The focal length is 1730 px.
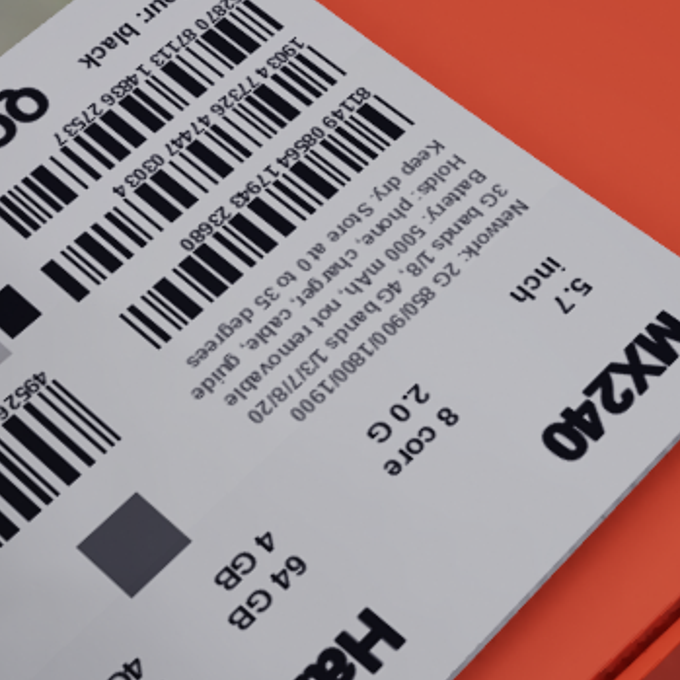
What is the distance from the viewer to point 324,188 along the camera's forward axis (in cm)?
17.1

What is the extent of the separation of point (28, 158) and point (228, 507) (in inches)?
1.74

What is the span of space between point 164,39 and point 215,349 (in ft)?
0.12

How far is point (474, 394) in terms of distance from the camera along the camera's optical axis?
0.16 metres

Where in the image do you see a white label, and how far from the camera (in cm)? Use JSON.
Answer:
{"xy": [240, 299], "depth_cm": 16.5}

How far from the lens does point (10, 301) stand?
167 millimetres

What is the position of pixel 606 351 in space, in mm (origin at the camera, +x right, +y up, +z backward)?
(25, -1, -158)

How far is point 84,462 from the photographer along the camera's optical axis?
0.16 metres

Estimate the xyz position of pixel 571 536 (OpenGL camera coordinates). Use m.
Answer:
(0.020, -0.017, -0.149)

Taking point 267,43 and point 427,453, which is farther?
point 267,43

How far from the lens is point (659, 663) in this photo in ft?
0.49

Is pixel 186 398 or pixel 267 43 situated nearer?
pixel 186 398

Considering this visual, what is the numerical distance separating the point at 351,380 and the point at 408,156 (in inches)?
1.02

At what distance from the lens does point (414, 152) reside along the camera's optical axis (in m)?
0.17

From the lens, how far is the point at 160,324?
6.48 inches

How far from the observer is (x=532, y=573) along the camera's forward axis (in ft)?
0.48
